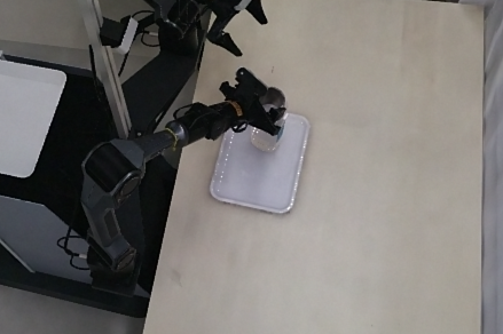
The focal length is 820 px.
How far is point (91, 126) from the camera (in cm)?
202.4
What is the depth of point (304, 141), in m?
1.94
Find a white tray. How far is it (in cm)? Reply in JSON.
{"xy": [276, 193], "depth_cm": 188.9}
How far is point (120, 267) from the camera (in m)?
1.68
